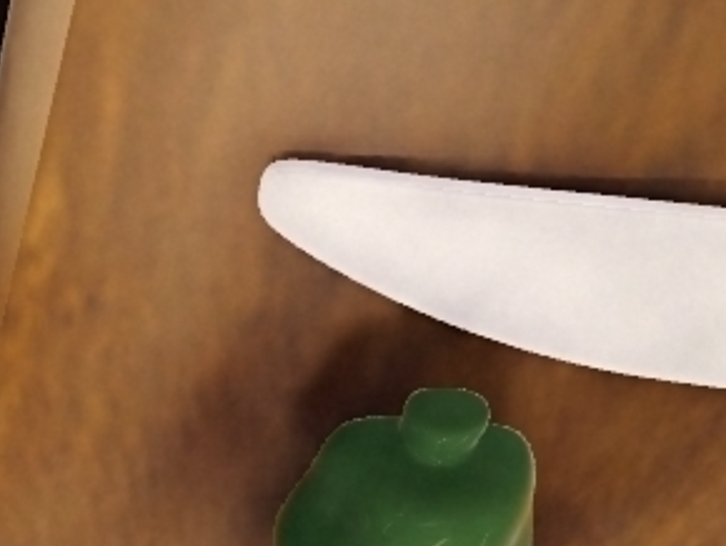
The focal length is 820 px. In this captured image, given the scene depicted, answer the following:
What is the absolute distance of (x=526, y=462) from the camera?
0.08 meters

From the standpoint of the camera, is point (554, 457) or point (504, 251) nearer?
point (504, 251)

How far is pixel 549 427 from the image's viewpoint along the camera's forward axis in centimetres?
11.1

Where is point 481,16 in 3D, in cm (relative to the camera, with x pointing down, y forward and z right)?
(-2.5, 8.0, 1.2)

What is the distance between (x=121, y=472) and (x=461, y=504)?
0.06 meters

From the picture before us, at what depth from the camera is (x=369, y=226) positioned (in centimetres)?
9.0

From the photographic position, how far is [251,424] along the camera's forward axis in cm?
11.4

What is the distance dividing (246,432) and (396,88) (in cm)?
5.5

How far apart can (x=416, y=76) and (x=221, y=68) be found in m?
0.02

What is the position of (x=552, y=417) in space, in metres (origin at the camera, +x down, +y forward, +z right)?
(0.019, 0.110, 0.026)

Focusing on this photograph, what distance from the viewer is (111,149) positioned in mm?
92

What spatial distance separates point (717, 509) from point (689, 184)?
5.6 cm

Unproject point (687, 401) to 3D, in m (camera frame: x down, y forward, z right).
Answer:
(0.017, 0.106, 0.043)

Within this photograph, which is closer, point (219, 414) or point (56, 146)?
point (56, 146)

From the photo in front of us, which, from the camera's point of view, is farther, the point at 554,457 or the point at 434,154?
the point at 554,457

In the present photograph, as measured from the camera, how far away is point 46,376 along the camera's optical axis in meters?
0.11

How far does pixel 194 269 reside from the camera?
3.94 inches

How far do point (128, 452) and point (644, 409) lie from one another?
72 mm

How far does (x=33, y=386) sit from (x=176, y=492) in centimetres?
2.6

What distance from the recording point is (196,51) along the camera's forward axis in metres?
0.08

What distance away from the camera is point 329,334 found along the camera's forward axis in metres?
0.10
